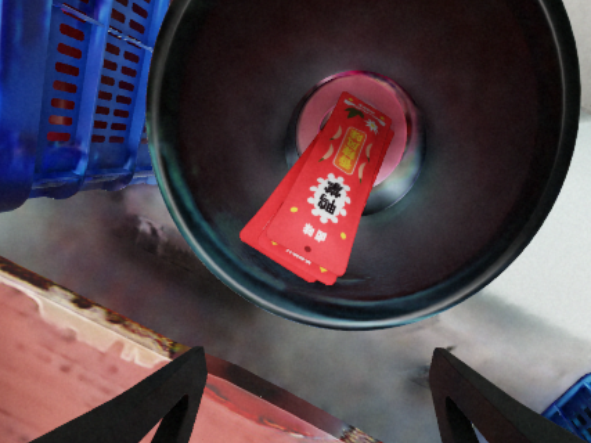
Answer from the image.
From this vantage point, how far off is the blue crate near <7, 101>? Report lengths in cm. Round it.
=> 33 cm
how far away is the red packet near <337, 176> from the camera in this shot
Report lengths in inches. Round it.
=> 11 in
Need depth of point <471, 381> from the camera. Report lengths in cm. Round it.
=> 8 cm
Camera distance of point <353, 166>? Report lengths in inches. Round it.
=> 12 in
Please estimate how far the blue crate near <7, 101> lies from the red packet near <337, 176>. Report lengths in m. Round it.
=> 0.32 m
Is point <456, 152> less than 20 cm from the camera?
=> No
